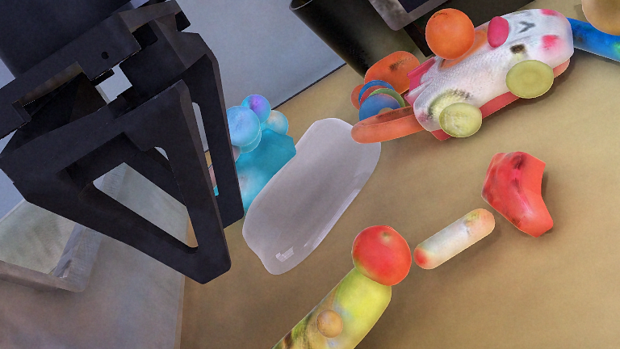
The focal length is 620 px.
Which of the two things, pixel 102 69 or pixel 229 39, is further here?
pixel 229 39

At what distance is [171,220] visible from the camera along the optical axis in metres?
0.507

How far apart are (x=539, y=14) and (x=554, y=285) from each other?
16.5 centimetres

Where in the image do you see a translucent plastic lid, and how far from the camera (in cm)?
(282, 238), 40.4 cm

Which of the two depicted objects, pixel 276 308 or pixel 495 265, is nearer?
pixel 495 265

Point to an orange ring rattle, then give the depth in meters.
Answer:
[383, 117], 0.404 meters

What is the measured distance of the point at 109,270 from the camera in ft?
1.270

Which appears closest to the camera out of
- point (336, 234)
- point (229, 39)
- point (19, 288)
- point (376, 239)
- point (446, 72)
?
point (376, 239)

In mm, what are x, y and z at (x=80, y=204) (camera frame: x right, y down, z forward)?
(-82, 11, 222)

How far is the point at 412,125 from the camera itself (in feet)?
1.234

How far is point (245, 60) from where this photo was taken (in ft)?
2.018

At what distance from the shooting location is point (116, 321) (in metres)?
0.358

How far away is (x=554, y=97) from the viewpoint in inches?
13.11

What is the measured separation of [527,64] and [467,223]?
105 mm

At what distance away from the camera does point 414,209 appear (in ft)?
1.143

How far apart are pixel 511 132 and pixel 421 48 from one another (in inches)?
6.00

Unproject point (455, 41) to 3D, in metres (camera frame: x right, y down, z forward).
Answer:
(0.080, -0.073, 0.341)

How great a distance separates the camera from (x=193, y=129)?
0.724ft

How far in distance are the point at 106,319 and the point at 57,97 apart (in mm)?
152
